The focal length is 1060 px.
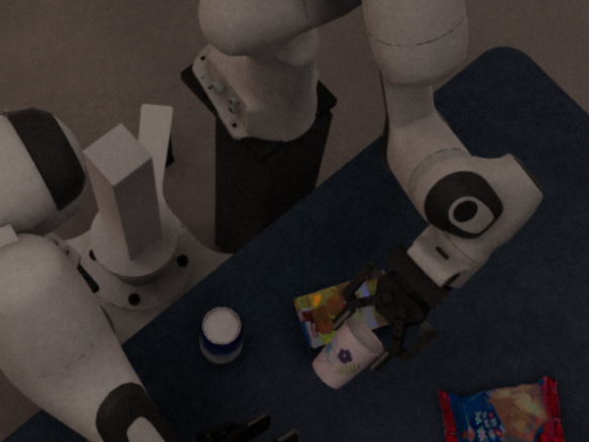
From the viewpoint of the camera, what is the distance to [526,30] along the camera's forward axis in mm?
2710

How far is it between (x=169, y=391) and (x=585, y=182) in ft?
2.535

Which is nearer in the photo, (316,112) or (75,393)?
(75,393)

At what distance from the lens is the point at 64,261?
975 mm

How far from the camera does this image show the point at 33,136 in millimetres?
968

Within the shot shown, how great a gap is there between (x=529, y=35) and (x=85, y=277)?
152.3 centimetres

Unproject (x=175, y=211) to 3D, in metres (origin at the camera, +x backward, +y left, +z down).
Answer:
(-2.470, 0.277, -0.022)

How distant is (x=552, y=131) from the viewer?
1.805 m

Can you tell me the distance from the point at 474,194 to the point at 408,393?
457 mm

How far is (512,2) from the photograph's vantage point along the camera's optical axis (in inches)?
107.67

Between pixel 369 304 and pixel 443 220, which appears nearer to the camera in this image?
pixel 443 220

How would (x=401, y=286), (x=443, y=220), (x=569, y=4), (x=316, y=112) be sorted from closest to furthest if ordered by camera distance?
(x=443, y=220), (x=401, y=286), (x=316, y=112), (x=569, y=4)

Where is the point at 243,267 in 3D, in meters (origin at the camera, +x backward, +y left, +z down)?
(-1.681, 0.081, 0.073)

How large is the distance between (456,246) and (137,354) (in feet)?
1.781

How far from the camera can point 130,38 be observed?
103.05 inches

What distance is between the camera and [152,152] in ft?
7.548

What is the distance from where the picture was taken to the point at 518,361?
1.661 meters
